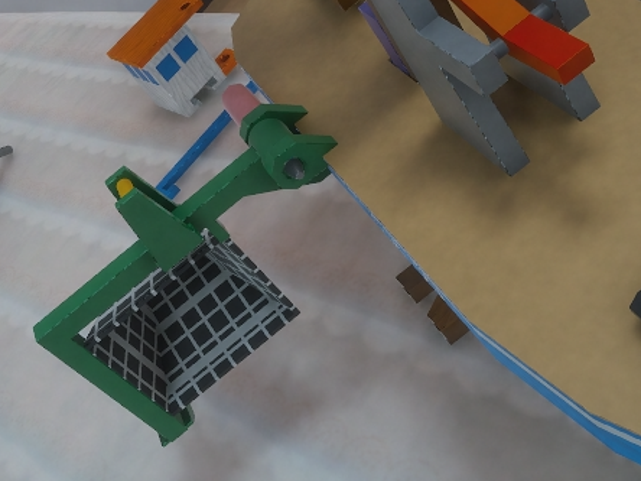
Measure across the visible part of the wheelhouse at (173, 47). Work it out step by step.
Actual span ≈ 8.2 cm
Opposite edges: (143, 16), (215, 89)
Span in the image = √((215 - 143)² + (89 - 16)²) = 103 px
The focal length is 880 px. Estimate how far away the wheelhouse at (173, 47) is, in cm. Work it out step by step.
Distance from the camera = focal length · actual span / span in the image = 880 · 8.2 / 103 = 70.1 cm
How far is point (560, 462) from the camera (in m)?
0.352
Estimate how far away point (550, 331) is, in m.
0.233
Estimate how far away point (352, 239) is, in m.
0.500
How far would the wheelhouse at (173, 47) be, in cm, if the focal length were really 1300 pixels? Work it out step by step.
Distance from the camera = focal length · actual span / span in the image = 1300 · 8.2 / 103 = 103.5 cm
